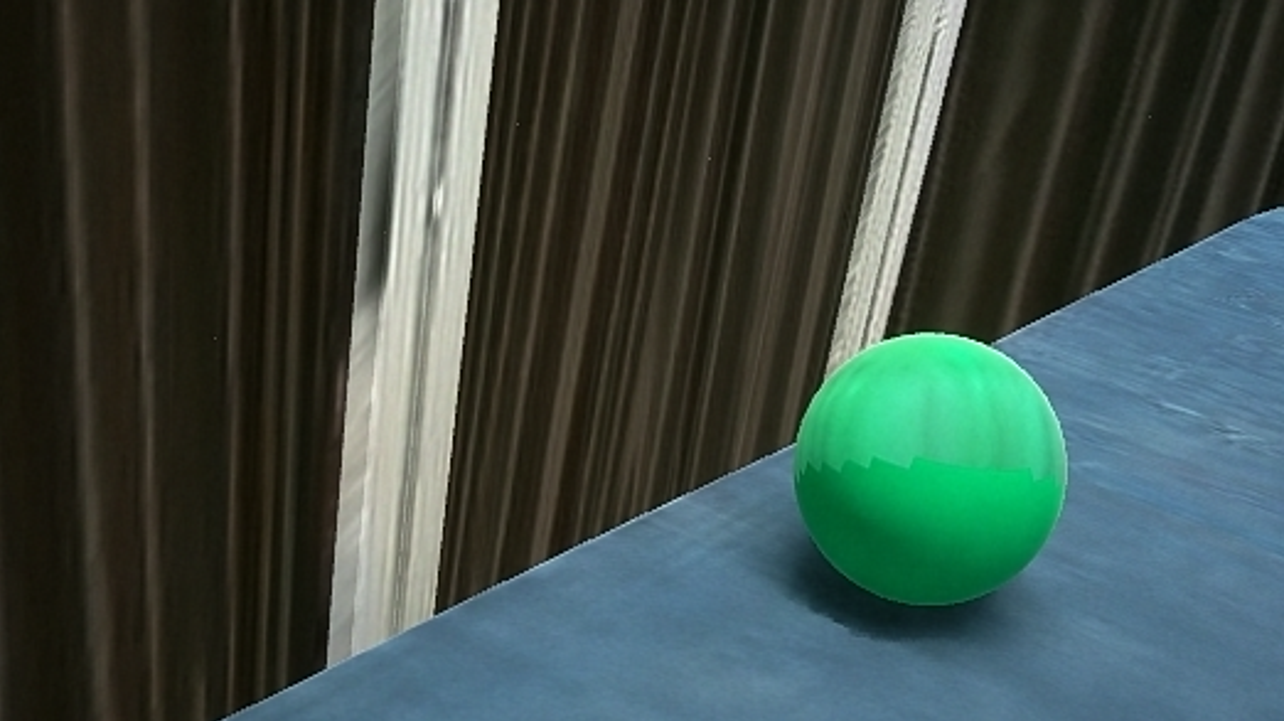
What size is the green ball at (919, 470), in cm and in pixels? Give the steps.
Real size: about 6.1 cm
Edges: (792, 470), (1067, 470)
Size in pixels = 1067 - 792 = 275 px
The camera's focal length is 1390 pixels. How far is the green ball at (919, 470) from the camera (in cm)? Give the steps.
Distance from the camera = focal length * real size / size in pixels = 1390 * 6.1 / 275 = 30.8 cm
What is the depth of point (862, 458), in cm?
29.7
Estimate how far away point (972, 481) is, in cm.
29.2
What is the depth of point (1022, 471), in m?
0.296
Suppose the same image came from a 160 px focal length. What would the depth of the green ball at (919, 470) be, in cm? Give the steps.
Distance from the camera = focal length * real size / size in pixels = 160 * 6.1 / 275 = 3.5 cm
